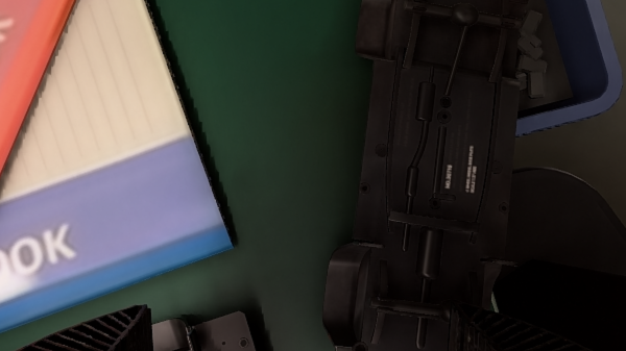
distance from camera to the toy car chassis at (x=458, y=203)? 23.0 centimeters
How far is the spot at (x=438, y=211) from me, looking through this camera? 22.8 centimeters
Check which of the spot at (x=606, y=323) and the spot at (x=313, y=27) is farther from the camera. the spot at (x=606, y=323)
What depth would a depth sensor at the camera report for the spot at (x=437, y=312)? 21.3 centimeters
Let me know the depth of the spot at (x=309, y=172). 25.0 centimeters
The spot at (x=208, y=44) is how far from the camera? 25.4 centimeters
